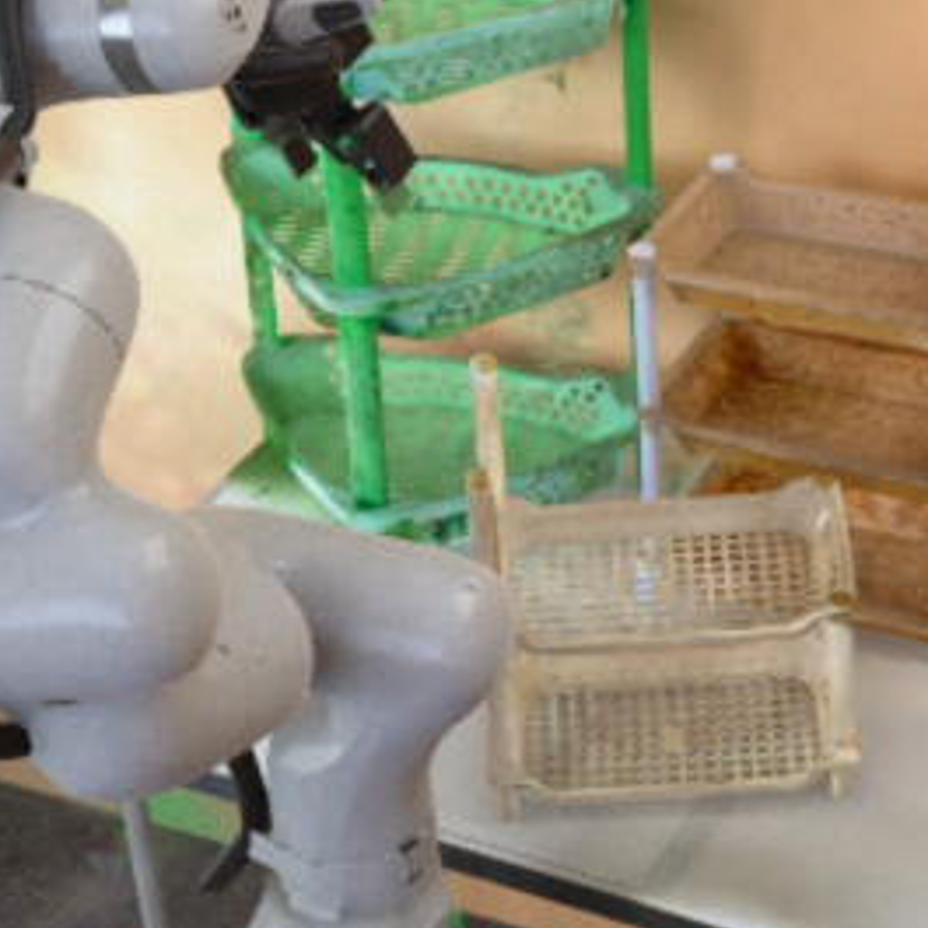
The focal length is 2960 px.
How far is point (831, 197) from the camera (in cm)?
246.5
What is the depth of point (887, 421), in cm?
250.1
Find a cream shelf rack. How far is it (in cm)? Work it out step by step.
Pixel: (817, 660)
Edge pixels: (487, 733), (850, 706)
Apparent span = √((850 - 487)² + (733 - 706)²) = 364 px
True span ≈ 27.6 cm
Depth = focal length × true span / apparent span = 2960 × 27.6 / 364 = 224.4 cm
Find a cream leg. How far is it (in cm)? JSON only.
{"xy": [488, 376], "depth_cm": 224.9}
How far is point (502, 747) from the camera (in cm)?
224.9
